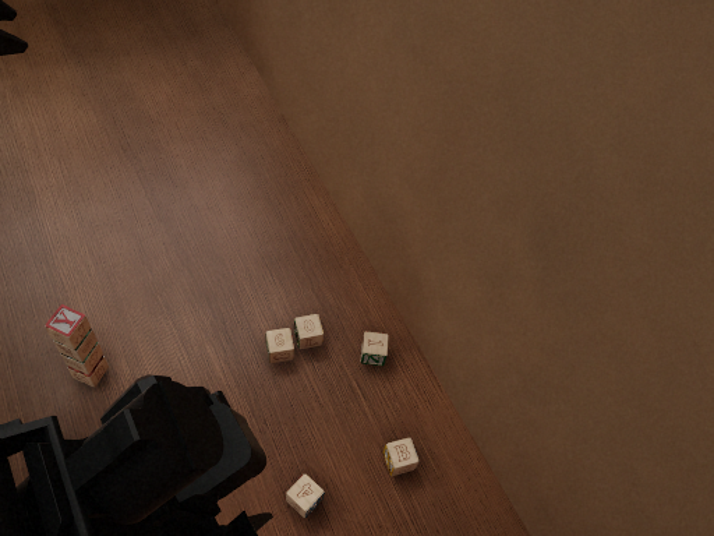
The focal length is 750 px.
[request] What's the spatial distance between the white cube at [278, 346] and the point at [589, 335]?
[reply] 0.406 metres.
[request] Please tell me the depth of the point at [589, 335] as seen from the camera.
[reply] 0.595 metres.
[request] hey which is further back, the point at [60, 173] or the point at [439, 184]
[reply] The point at [60, 173].
[request] As seen in the photo, which lies farther from the camera: the point at [554, 452] or the point at [20, 194]?
[reply] The point at [20, 194].
[request] Give me the range from the camera to the point at [536, 503].
[reply] 0.789 metres.
